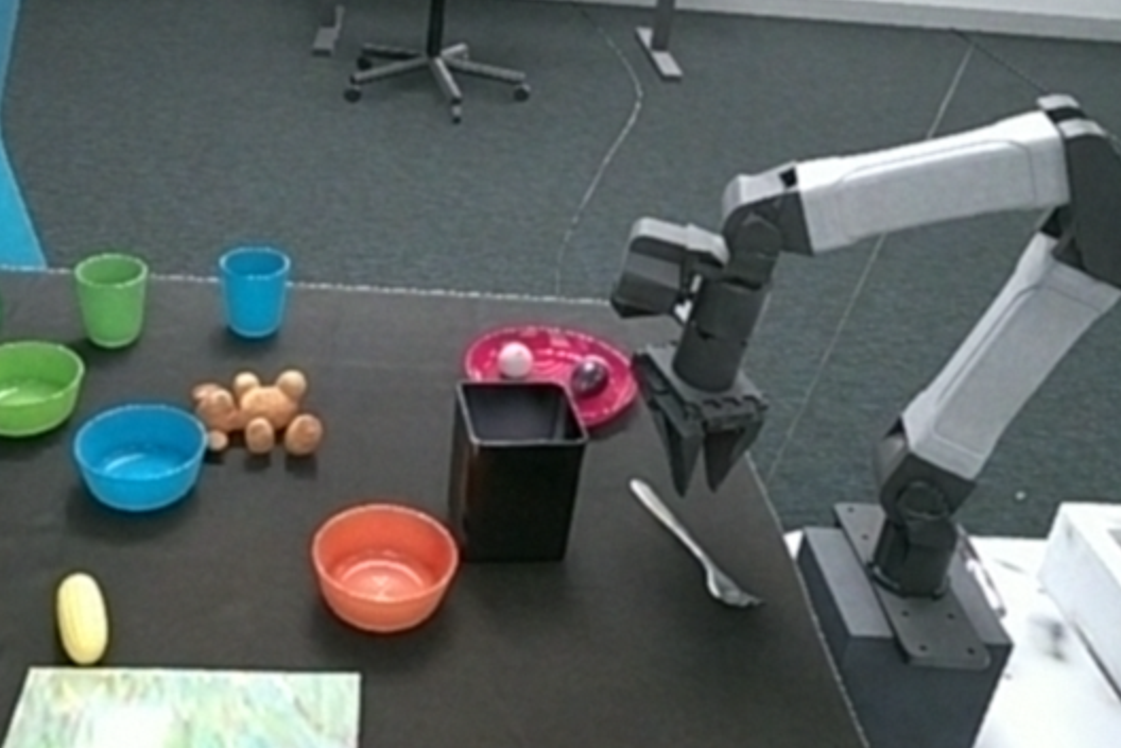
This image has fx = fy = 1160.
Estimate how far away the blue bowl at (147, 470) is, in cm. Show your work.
Actual span ~ 11.5 cm
Edge pixels: (76, 457), (201, 457)
Span in pixels = 201 - 76 = 125 px
Distance from the camera = focal length * actual span / span in pixels = 1160 * 11.5 / 125 = 106.7 cm
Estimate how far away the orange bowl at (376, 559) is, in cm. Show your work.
Actual span ~ 11.3 cm
Edge pixels: (316, 568), (454, 568)
Span in pixels = 454 - 316 = 138 px
Distance from the camera = focal length * actual span / span in pixels = 1160 * 11.3 / 138 = 95.0 cm
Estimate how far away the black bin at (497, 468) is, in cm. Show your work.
Actual span ~ 15.9 cm
Edge pixels: (518, 380), (518, 563)
Span in pixels = 563 - 380 = 183 px
Distance from the camera = focal length * actual span / span in pixels = 1160 * 15.9 / 183 = 100.8 cm
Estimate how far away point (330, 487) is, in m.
1.10
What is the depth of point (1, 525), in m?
1.02
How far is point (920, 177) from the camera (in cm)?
86.6
